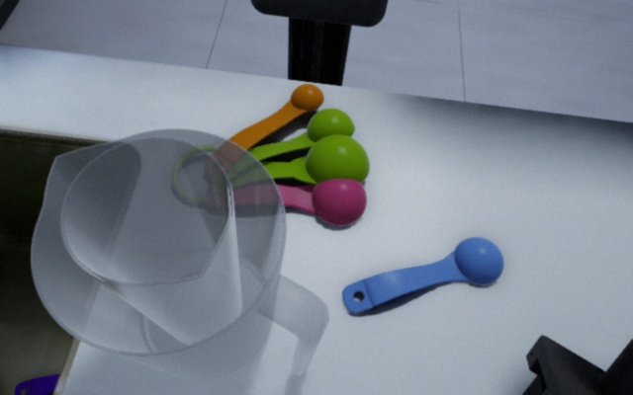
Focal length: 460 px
> Is it more than 30 in from the camera to the blue measuring spoon @ (471, 268)? Return a boolean.
false
> the depth at the small clear jug @ (130, 220)?
~7.9 in
> Estimate the distance between the camera and the spot at pixel (406, 127).
~14.1 in
> How much distance separates the camera from the spot at pixel (361, 198)?
~12.1 in
> Check if the spot at pixel (118, 4) is closer to camera than the spot at pixel (468, 174). Return a boolean.
false
> Which one's further back, the spot at pixel (592, 170) or the spot at pixel (552, 364)?
the spot at pixel (592, 170)
> How far would I have to move to get from the blue measuring spoon @ (471, 268) to the small clear jug @ (130, 220) in a straight line?
~8.1 in
> does the camera sit more than 24 in from the spot at pixel (526, 372)
Return a boolean.
false
